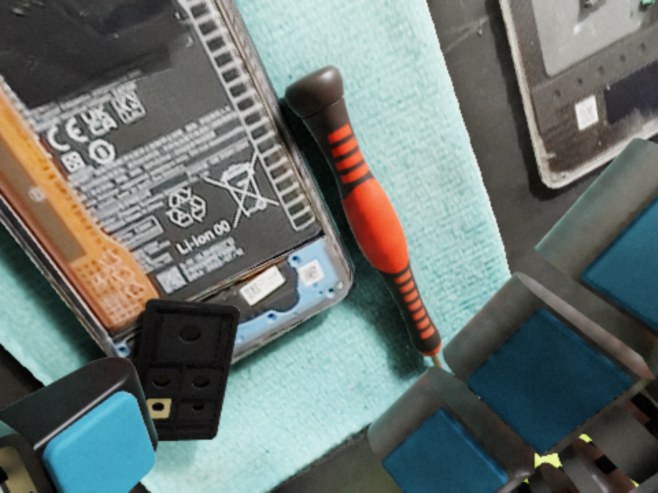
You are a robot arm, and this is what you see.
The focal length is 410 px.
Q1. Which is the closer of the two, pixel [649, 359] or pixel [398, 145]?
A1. pixel [398, 145]

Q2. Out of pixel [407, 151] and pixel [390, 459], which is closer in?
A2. pixel [390, 459]

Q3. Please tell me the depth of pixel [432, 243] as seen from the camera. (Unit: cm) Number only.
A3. 13.5

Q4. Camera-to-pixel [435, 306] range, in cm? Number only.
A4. 14.3

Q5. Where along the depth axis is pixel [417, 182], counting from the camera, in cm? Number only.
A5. 12.7

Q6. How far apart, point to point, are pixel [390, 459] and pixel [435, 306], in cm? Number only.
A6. 5.9

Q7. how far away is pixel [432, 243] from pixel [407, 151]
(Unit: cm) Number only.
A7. 3.2

